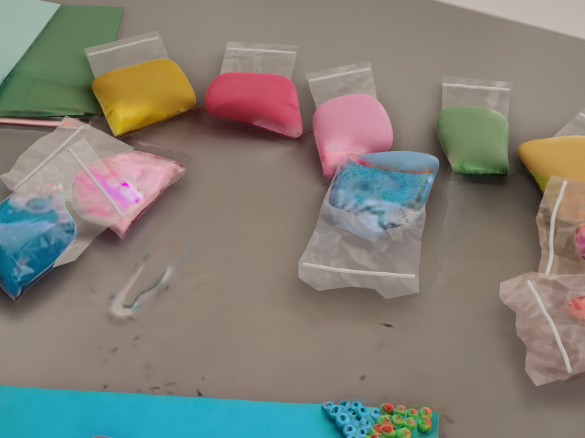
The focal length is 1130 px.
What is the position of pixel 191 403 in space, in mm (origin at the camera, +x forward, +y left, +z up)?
(541, 48, -88)

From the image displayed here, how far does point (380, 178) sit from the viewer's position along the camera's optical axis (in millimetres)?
602

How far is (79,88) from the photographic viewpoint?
681mm

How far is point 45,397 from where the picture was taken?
0.546m

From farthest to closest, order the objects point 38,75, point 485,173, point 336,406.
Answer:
point 38,75 > point 485,173 > point 336,406

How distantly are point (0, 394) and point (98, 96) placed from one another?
0.646ft

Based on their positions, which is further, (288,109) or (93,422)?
(288,109)

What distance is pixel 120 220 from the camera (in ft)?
1.981

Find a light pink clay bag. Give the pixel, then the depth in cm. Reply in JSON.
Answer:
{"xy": [352, 109], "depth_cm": 64.1}

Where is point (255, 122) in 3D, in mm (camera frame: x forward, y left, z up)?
(650, 21, 56)

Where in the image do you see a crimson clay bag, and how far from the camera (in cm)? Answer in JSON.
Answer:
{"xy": [264, 75], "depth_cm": 66.2}

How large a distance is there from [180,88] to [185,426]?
0.711 feet

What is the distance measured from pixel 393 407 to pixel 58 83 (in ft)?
0.975

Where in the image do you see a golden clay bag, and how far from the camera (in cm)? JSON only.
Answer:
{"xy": [132, 88], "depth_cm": 65.8}

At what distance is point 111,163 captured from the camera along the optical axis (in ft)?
2.066

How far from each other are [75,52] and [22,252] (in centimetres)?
17.4

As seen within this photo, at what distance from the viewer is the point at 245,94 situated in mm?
650

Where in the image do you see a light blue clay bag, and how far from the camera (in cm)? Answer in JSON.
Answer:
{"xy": [387, 184], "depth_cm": 59.9}

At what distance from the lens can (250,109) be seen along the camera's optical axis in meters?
0.648

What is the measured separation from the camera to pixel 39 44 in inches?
27.86

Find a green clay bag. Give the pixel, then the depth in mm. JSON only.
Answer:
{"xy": [486, 107], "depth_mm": 652}

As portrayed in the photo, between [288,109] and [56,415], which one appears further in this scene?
[288,109]
